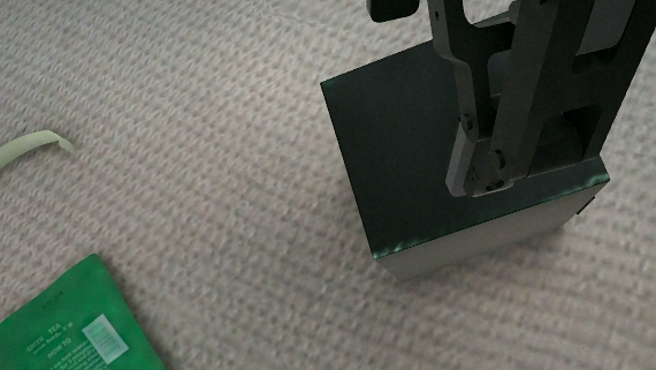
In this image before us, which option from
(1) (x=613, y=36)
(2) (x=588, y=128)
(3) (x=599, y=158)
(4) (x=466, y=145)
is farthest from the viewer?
(3) (x=599, y=158)

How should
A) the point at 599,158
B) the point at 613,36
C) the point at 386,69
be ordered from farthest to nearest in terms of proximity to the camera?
the point at 386,69 > the point at 599,158 > the point at 613,36

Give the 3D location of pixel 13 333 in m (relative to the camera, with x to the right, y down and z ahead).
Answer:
(-0.188, 0.089, 0.336)

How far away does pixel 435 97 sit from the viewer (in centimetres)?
23.8

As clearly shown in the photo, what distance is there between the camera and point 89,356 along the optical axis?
323 mm

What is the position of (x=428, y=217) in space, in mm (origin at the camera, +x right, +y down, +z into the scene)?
(42, 13, 229)

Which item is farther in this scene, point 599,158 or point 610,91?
point 599,158

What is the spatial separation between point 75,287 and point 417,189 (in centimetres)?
22.7

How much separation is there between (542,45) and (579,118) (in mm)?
36

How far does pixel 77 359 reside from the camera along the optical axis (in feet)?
1.062

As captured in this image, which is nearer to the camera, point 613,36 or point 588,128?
point 613,36

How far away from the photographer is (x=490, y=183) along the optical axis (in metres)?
0.180

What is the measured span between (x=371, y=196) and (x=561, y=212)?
96 mm

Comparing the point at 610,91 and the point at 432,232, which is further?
the point at 432,232

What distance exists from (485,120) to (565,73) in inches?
1.46

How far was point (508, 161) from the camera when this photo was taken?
0.136m

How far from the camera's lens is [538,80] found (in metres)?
0.112

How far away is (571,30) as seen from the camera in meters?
0.104

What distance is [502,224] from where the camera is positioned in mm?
242

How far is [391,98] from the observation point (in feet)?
0.791

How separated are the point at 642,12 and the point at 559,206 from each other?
0.151 metres

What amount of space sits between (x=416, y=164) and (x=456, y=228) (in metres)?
0.032

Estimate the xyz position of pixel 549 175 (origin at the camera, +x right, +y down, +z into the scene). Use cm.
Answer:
(9.0, -0.4, 22.3)
